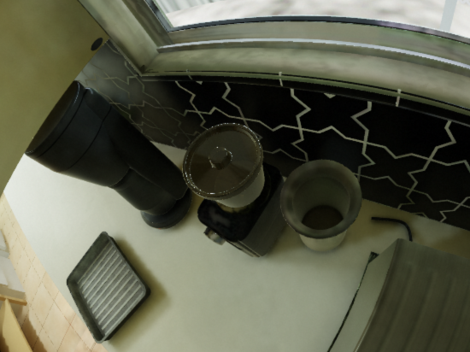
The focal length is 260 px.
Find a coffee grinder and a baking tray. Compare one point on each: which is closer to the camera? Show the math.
Coffee grinder: pixel (235, 220), depth ≈ 41.7 cm
Baking tray: pixel (108, 281), depth ≈ 67.6 cm
Compare the depths: 41.7 < 67.6
Answer: coffee grinder
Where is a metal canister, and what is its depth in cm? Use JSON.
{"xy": [334, 208], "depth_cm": 49.1}
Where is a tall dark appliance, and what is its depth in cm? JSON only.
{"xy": [156, 202], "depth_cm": 61.1}
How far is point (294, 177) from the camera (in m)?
0.398
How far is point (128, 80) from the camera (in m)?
0.530
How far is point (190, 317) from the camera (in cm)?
52.6
